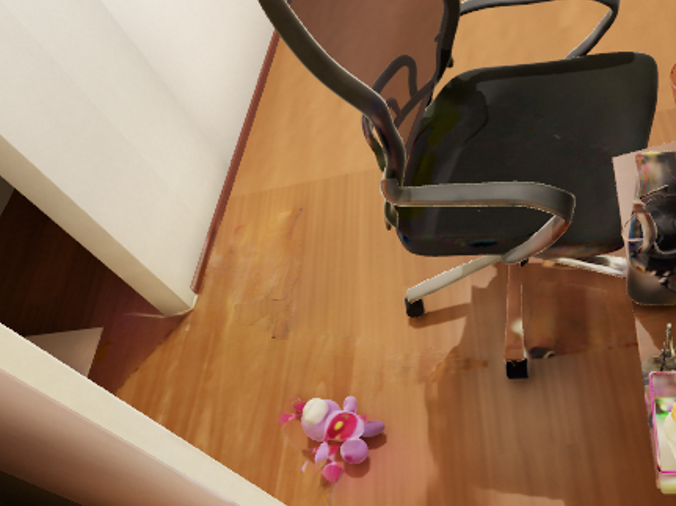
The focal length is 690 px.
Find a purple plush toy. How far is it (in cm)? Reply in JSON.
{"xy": [317, 425], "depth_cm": 167.9}
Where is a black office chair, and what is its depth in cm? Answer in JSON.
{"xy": [508, 157], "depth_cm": 132.9}
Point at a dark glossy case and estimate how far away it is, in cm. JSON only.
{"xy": [665, 242], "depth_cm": 75.4}
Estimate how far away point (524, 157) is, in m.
1.312
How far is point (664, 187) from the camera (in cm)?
78.9
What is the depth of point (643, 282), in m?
0.767
